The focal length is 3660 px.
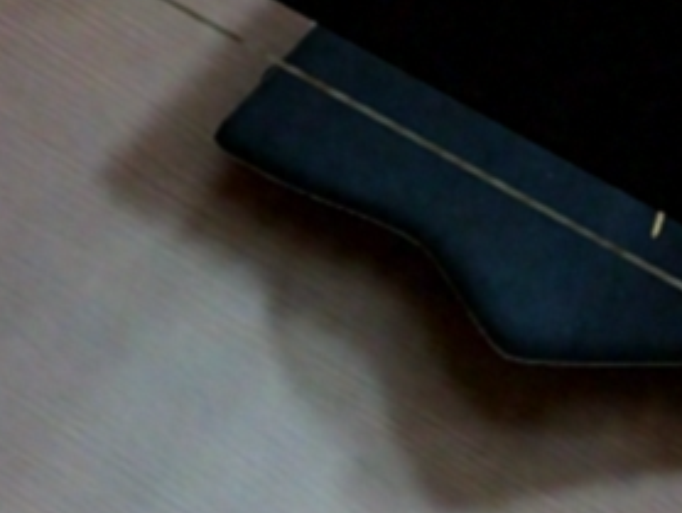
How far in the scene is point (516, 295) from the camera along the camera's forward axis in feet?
2.457

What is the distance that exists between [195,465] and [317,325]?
1.85 inches

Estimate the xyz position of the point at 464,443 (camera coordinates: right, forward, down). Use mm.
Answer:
(26, 755, 39)

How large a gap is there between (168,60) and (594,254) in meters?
0.115

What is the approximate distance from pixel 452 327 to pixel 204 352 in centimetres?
5.4

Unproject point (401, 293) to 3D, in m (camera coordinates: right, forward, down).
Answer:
(0.013, 0.779, 0.008)

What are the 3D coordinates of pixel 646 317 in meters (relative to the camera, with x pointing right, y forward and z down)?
(0.063, 0.755, 0.013)

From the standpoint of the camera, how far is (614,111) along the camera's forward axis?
314 mm

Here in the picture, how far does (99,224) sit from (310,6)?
18.39 inches

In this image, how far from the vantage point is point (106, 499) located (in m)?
0.734

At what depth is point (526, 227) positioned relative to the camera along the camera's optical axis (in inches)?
30.14

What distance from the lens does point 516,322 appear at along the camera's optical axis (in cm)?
74.3

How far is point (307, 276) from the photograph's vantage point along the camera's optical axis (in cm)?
77.9

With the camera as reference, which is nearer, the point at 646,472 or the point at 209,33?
the point at 646,472

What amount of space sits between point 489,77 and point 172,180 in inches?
18.93

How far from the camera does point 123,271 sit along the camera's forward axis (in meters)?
0.774

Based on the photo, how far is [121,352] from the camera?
2.491 ft

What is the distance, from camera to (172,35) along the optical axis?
82.2cm

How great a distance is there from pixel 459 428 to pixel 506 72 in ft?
1.460

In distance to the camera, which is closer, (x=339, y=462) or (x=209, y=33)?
(x=339, y=462)
